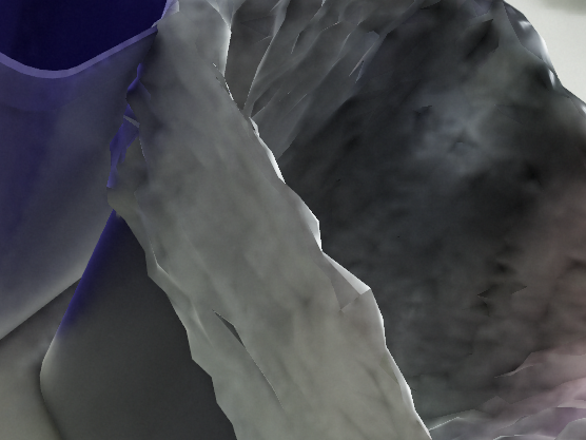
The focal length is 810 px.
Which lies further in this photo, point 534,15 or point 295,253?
point 534,15

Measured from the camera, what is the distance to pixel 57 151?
40.5 centimetres

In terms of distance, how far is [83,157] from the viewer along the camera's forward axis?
0.449m

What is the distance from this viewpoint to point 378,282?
61.2cm

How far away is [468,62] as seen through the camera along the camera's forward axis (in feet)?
1.793

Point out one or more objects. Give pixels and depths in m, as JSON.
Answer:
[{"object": "bin", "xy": [325, 148], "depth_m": 0.600}]

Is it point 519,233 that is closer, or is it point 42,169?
point 42,169

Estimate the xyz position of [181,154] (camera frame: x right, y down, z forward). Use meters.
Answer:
(-0.053, -0.031, 0.388)

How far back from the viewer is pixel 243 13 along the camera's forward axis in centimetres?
42.9

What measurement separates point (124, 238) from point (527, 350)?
0.894ft

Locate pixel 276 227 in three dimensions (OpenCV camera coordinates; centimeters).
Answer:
(-0.7, 0.3, 35.2)

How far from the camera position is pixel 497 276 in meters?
0.556

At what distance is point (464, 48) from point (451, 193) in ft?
0.315

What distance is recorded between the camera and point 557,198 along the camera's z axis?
516 mm

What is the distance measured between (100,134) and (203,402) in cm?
16.1

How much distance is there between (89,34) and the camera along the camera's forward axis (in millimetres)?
592

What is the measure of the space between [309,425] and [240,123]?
137mm

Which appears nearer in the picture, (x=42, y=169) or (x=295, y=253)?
(x=295, y=253)
